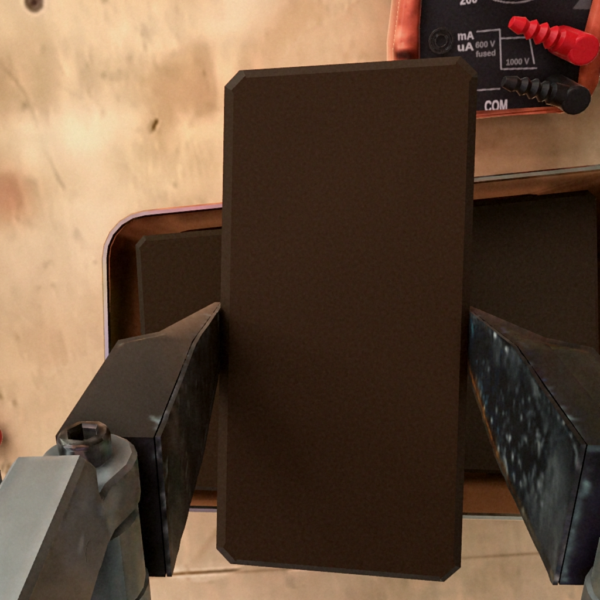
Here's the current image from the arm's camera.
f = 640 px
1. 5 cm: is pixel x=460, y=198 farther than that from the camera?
yes
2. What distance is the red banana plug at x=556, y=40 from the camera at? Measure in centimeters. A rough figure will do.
about 22 cm
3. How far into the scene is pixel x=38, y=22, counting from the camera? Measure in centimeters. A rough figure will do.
about 30 cm
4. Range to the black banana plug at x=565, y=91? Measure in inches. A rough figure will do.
about 9 in
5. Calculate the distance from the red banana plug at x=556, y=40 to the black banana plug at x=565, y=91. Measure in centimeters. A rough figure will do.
about 2 cm
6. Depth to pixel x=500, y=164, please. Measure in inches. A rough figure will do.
about 12 in
